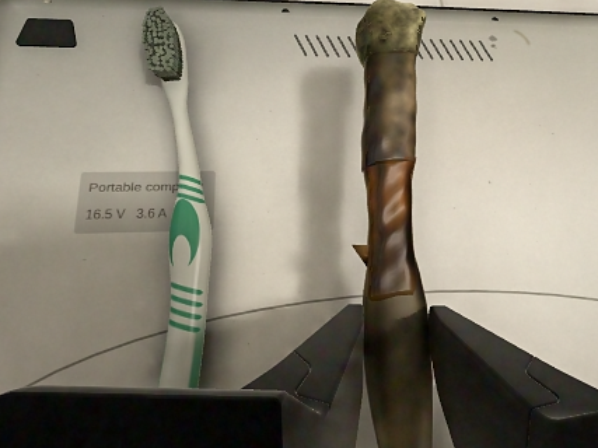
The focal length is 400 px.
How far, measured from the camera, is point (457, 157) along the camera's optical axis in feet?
0.499

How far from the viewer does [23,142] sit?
0.155m

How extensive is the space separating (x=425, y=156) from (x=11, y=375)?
0.521ft

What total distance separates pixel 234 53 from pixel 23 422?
0.488 feet

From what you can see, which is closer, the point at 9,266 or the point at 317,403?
the point at 317,403

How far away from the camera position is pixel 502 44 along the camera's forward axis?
0.526 feet

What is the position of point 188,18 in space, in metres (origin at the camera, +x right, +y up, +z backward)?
(-0.044, 0.085, -0.163)

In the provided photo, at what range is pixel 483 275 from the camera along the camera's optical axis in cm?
14.5

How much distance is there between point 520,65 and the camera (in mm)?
158

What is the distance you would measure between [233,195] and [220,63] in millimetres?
55

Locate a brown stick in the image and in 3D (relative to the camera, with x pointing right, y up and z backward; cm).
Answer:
(388, 231), at (2.5, -0.2, -10.6)

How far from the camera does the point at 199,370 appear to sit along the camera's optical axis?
13.6 cm

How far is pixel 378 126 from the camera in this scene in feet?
0.357

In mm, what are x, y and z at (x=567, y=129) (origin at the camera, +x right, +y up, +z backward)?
(116, 40, -153)

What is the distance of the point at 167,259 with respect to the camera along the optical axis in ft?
0.484

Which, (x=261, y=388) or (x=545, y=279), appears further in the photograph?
(x=545, y=279)

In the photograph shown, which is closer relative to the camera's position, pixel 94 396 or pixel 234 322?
pixel 94 396

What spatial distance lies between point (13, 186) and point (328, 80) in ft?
0.395
